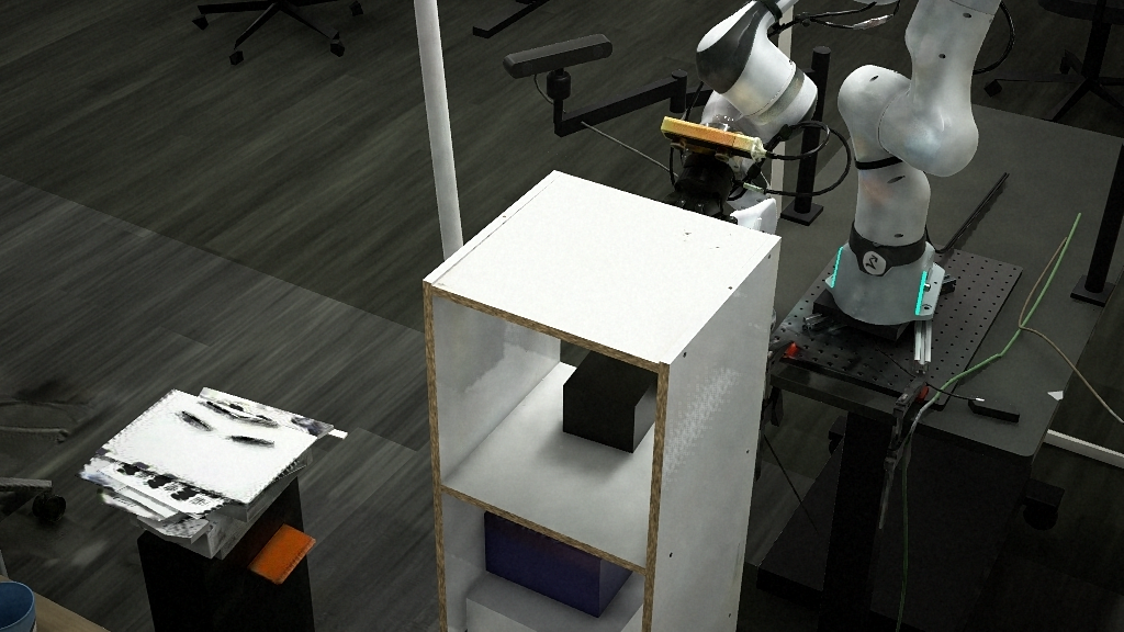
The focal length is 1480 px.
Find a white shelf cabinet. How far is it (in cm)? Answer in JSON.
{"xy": [606, 503], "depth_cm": 180.6}
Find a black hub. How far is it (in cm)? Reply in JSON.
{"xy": [985, 410], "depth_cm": 227.7}
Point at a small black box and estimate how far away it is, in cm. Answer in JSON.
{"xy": [599, 421], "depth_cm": 187.8}
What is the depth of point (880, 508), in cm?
266.5
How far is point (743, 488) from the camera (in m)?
1.937
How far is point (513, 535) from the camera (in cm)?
195.9
